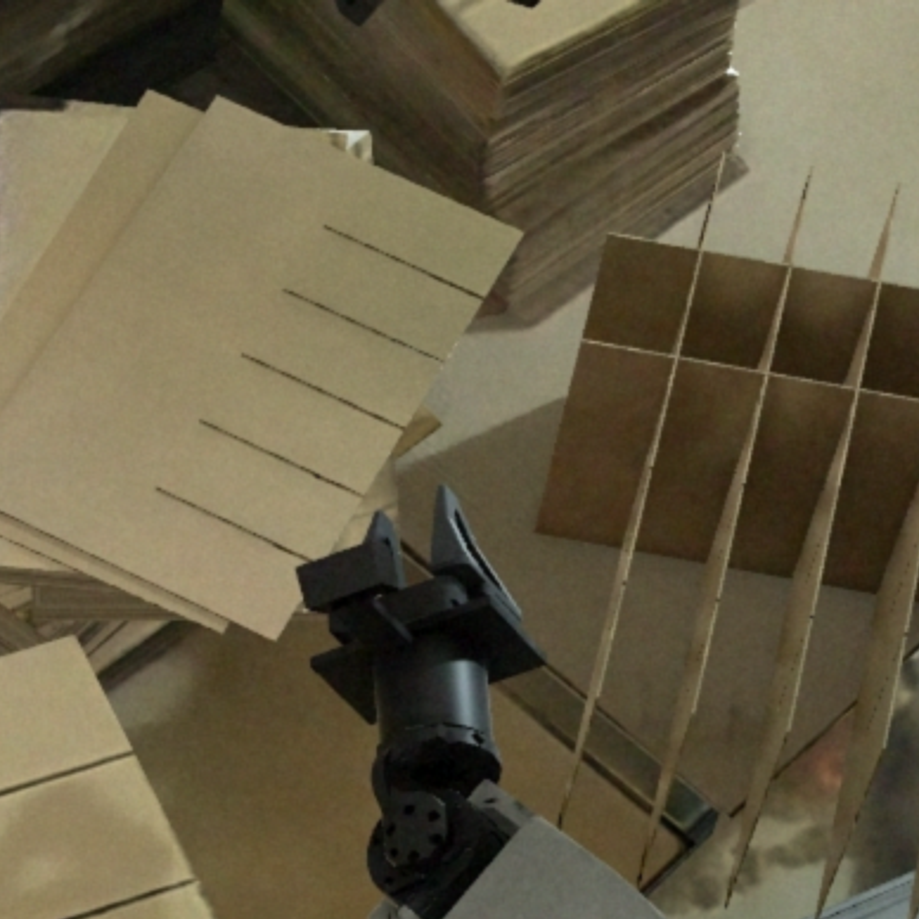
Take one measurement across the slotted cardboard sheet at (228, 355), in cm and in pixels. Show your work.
Actual size: about 20.0 cm
Endpoints: (95, 274), (390, 454)
Size in pixels = sqrt((390 - 95)^2 + (454 - 274)^2) = 346 px
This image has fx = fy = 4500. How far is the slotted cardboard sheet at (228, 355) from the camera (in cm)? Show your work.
Distance from the camera = focal length * actual size / size in pixels = 4500 * 20.0 / 346 = 260.1 cm
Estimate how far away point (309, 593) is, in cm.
221.3
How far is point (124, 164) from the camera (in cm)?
258.8
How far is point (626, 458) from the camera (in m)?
2.665
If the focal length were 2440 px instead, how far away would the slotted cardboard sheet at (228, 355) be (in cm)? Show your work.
Distance from the camera = focal length * actual size / size in pixels = 2440 * 20.0 / 346 = 141.0 cm
